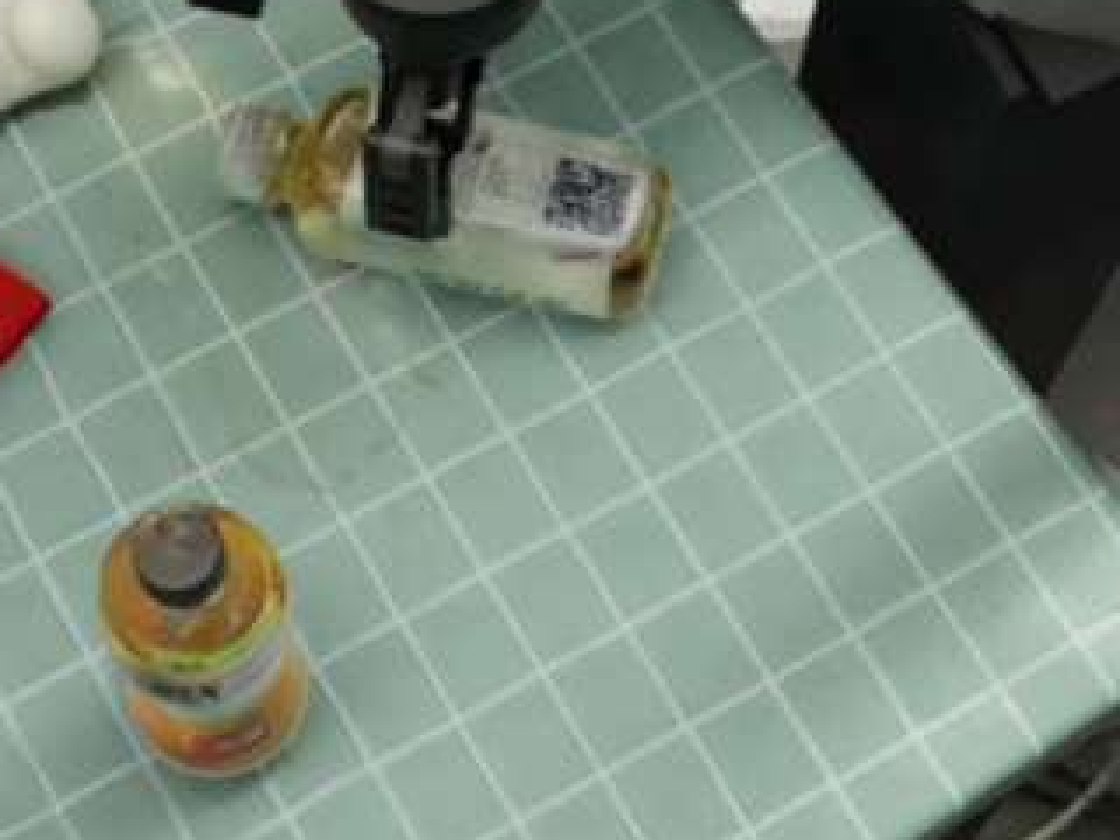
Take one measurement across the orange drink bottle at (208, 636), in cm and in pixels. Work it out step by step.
Real span ≈ 6.3 cm
Edge pixels: (116, 667), (289, 609)
Span in the image = √((289 − 116)² + (667 − 609)²) = 182 px
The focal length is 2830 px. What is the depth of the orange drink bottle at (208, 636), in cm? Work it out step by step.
Distance = focal length × real span ÷ span in the image = 2830 × 6.3 ÷ 182 = 98.0 cm
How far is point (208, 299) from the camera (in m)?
1.194
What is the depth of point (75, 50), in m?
1.193
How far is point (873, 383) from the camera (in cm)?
117.9
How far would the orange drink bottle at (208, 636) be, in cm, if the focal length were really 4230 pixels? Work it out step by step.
Distance = focal length × real span ÷ span in the image = 4230 × 6.3 ÷ 182 = 146.4 cm
